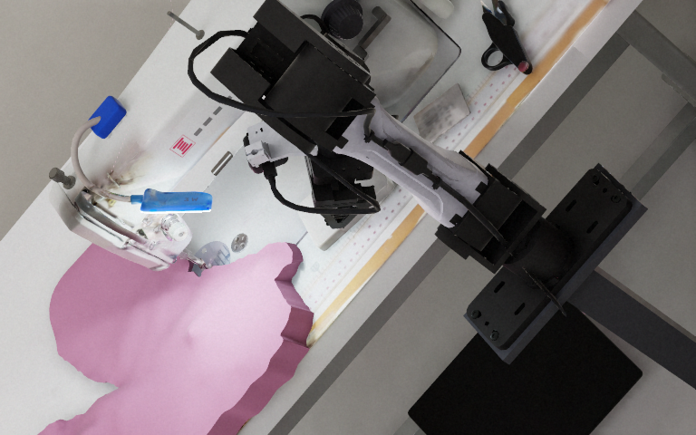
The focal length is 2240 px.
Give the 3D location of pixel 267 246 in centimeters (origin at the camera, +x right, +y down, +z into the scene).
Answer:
(-9.0, 3.2, 251.7)

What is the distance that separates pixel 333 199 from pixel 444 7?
0.900ft

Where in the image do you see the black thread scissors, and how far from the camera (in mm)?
(511,54), 2406 mm

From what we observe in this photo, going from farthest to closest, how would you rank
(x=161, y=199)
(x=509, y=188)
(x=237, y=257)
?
1. (x=237, y=257)
2. (x=161, y=199)
3. (x=509, y=188)

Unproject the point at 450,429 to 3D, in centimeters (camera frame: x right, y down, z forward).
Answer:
(14.5, 29.8, 316.1)

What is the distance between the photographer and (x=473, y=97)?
2.43 metres

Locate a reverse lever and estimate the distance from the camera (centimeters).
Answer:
(381, 16), 241.6 centimeters

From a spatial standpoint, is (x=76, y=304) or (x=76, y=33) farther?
(x=76, y=33)

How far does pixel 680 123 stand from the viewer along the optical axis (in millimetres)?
3168

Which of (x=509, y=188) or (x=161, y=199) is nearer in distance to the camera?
(x=509, y=188)

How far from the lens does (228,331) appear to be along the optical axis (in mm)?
2464

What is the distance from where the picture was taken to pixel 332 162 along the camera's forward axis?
7.809ft

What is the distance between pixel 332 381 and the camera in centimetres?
294.4

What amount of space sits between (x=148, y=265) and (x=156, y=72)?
0.23 m

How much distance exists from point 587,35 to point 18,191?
1308 mm

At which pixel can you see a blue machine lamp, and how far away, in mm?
(193,198), 2381 mm

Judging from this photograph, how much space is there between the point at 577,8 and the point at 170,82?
1.451ft

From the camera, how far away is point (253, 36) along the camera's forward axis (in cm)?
205.8

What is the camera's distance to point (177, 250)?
2.52m

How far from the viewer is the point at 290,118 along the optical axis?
1.99 m
